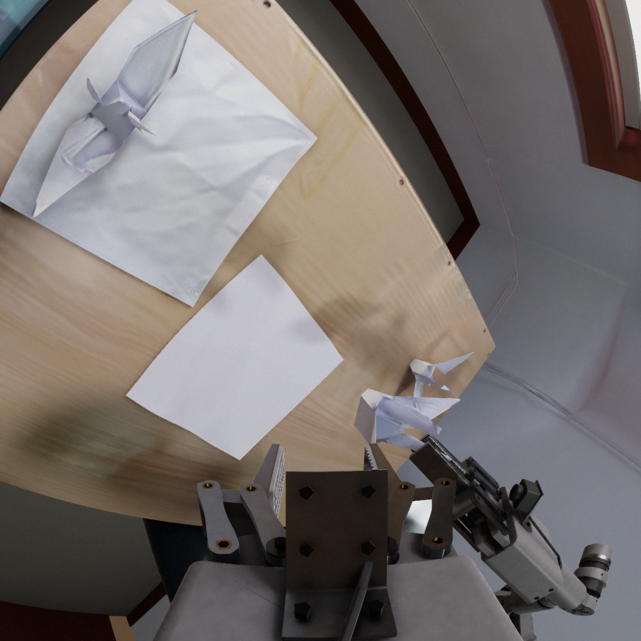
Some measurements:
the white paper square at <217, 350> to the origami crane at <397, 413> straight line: 20 cm
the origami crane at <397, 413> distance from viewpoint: 29 cm
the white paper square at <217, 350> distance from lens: 37 cm
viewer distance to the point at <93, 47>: 17 cm
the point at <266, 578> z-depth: 8 cm
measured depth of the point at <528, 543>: 23 cm
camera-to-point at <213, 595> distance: 7 cm
